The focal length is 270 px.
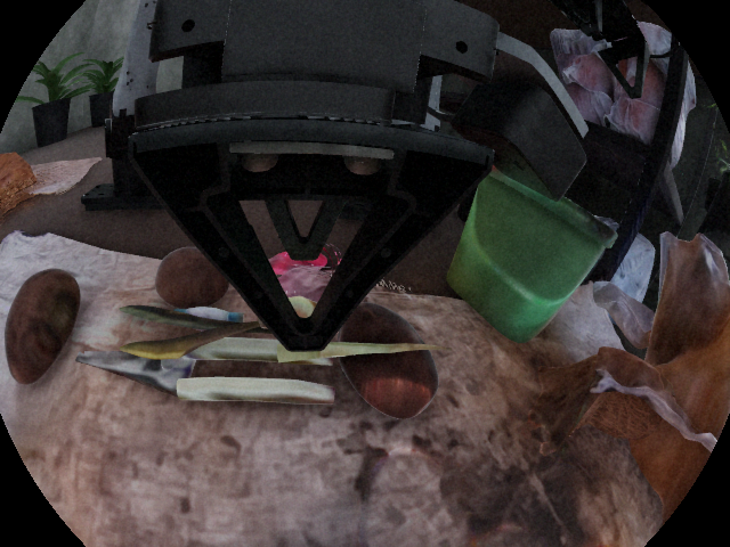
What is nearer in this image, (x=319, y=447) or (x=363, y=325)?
(x=319, y=447)

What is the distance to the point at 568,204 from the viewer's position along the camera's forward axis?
0.559 ft

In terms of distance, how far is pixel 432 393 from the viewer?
0.504ft

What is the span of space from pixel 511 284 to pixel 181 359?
0.288m

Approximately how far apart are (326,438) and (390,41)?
178mm

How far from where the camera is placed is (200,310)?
0.171 m

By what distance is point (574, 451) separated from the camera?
5.60 inches

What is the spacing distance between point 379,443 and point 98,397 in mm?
190

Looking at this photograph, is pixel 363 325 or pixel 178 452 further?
pixel 363 325

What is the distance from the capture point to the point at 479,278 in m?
0.271

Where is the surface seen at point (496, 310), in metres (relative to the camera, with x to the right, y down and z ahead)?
(0.138, 0.039, 0.258)

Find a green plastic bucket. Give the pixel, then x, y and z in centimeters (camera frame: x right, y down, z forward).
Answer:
(532, 245), at (15.2, -2.5, 21.2)

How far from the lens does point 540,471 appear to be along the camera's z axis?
0.132m

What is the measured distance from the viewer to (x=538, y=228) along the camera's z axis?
0.666 ft

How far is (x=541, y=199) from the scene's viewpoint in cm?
19.1

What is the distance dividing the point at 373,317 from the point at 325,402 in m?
0.067

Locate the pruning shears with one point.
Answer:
[181,388]

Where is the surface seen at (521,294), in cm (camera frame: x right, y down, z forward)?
(15.2, 2.0, 23.0)
